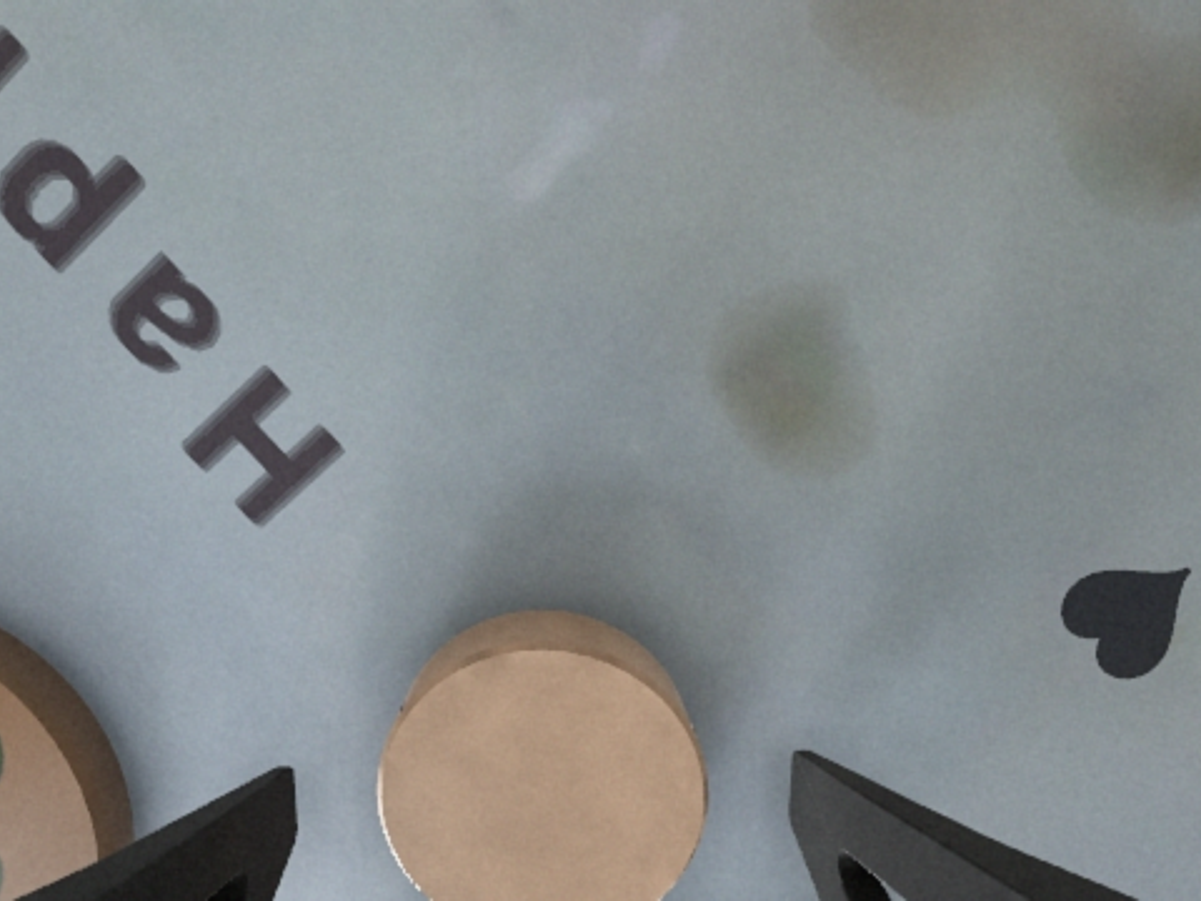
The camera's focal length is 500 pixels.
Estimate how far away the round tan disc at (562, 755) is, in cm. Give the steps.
True size ≈ 5.4 cm
Edge pixels: (380, 755), (703, 755)
Apparent size = 703 - 380 = 323 px
Distance = focal length * true size / apparent size = 500 * 5.4 / 323 = 8.4 cm
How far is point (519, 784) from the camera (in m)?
0.08
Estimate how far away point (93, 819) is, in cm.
9.3
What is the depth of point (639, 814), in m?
0.08
